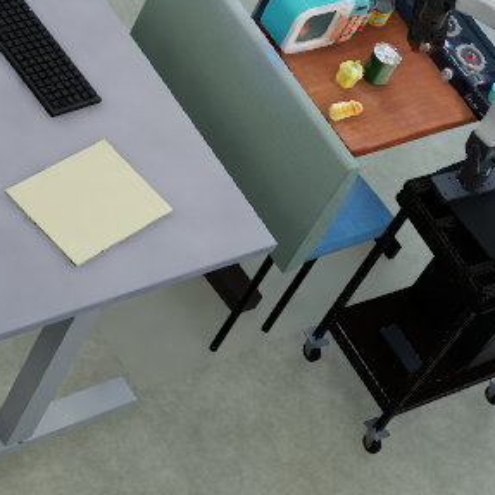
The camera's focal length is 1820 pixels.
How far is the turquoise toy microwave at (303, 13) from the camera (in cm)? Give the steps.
Real size ~ 25.5 cm
Opposite edges: (262, 23), (368, 0)
Size in pixels = sqrt((368 - 262)**2 + (23 - 0)**2) = 108 px
Distance = focal length * real size / size in pixels = 1820 * 25.5 / 108 = 429.7 cm
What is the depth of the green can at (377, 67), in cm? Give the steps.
Real size ~ 10.1 cm
Opposite edges: (369, 82), (391, 46)
Size in pixels = sqrt((391 - 369)**2 + (82 - 46)**2) = 42 px
Distance = focal length * real size / size in pixels = 1820 * 10.1 / 42 = 437.7 cm
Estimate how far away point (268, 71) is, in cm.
405.4
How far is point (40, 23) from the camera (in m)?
3.892
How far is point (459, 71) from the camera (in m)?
4.456
